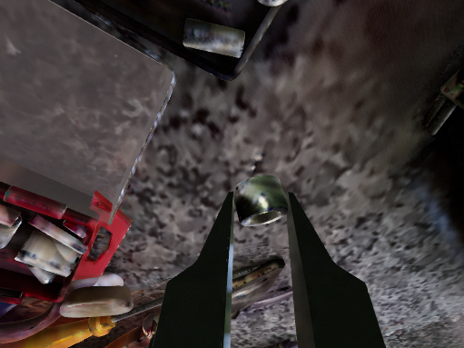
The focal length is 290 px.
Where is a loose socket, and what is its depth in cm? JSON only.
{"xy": [253, 196], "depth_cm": 8.4}
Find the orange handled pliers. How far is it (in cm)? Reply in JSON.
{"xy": [258, 286], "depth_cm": 21.3}
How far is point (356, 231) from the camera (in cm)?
20.1
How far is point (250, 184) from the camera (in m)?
0.085
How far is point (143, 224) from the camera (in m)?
0.181
